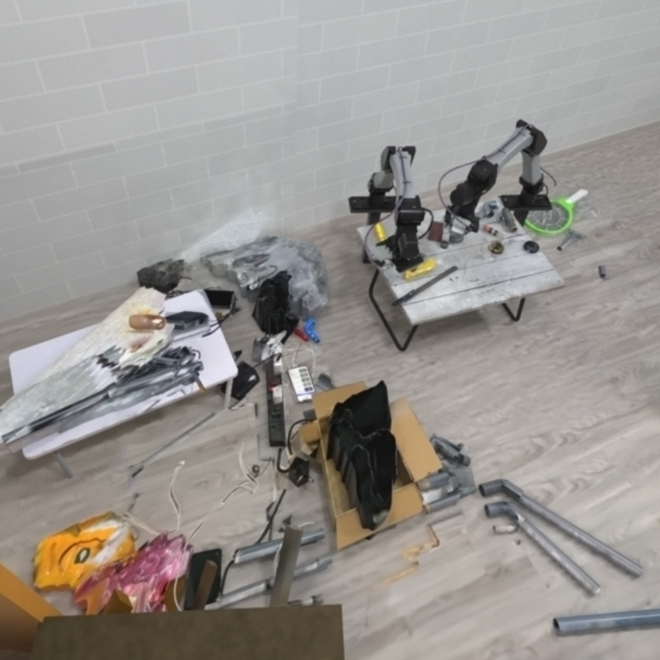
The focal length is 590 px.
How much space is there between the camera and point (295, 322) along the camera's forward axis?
2232mm

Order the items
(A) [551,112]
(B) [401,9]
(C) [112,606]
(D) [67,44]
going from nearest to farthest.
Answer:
(C) [112,606] → (D) [67,44] → (B) [401,9] → (A) [551,112]

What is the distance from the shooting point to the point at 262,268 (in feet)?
7.763

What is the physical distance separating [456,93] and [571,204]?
835 millimetres

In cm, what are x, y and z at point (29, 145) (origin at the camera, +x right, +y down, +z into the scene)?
(-91.5, -56.4, 181.0)

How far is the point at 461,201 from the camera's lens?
1.947 metres

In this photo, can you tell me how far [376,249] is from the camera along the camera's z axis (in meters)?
1.907

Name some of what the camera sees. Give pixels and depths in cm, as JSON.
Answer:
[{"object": "long grey pipe", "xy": [589, 622], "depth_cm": 168.8}, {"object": "long grey pvc pipes", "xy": [547, 545], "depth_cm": 182.4}, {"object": "black power strip", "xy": [274, 441], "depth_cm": 197.7}, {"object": "cardboard box", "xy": [331, 484], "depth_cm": 193.1}, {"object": "black bag", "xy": [356, 420], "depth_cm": 191.1}]

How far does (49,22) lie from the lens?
158.8cm

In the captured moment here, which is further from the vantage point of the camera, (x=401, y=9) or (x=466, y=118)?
(x=466, y=118)

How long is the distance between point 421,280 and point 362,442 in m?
0.620

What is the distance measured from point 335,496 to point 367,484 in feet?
0.691

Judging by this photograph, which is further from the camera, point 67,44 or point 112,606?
point 67,44

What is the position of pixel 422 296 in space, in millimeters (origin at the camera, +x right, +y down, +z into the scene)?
(321, -116, 2039)

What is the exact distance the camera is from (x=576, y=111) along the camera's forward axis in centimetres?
297.6

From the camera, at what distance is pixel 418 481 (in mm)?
1899

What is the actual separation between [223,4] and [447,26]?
2.958 ft

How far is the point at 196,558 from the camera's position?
1.762 meters
